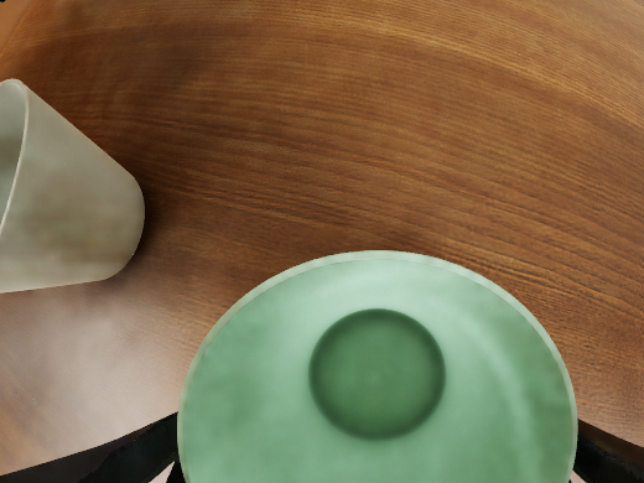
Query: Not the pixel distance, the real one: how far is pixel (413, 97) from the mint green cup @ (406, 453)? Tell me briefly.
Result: ~14.9 cm
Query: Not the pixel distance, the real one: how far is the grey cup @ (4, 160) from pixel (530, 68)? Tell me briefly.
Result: ~25.3 cm
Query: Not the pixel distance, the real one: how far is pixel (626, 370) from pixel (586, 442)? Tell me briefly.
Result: ~11.0 cm
